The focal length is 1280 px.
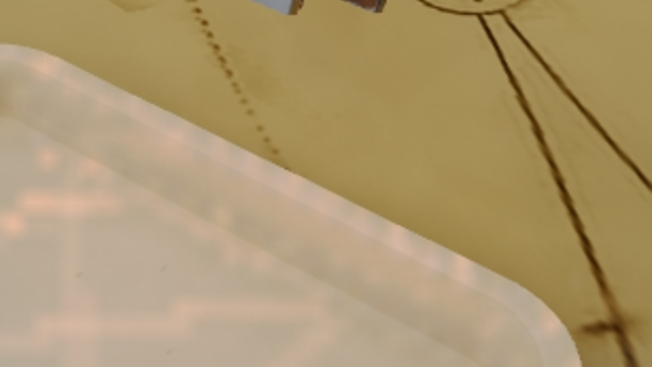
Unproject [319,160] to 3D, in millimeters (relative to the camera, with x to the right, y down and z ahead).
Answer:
(-2, -7, 402)

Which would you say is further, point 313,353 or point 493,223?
point 493,223

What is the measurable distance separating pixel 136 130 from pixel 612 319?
148 millimetres

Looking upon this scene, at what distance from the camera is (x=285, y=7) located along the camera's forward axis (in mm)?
327

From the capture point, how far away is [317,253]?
1.182 feet

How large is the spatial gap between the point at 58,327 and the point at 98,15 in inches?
5.86

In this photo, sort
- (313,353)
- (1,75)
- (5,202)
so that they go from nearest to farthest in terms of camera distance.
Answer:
1. (313,353)
2. (5,202)
3. (1,75)

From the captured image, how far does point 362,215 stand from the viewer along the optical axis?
0.356 metres

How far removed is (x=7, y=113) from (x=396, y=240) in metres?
0.137

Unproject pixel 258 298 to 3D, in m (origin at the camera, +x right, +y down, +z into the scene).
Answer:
(-0.019, 0.032, 0.354)

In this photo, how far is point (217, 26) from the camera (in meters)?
0.452

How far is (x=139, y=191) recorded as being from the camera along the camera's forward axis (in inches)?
15.08

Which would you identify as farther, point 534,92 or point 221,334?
point 534,92

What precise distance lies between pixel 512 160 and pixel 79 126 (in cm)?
13.6

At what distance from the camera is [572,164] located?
407 mm

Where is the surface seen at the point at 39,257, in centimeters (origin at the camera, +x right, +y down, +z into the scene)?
(-8.1, 2.1, 36.1)

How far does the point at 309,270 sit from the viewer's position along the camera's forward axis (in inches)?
14.22

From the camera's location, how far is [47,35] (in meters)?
0.443

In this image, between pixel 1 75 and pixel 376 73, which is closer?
pixel 1 75

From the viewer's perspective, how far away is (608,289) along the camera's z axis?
14.45 inches

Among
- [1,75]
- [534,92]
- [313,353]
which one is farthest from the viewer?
[534,92]

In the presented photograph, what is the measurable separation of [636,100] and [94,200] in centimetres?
18.3

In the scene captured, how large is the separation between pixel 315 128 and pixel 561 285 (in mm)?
96
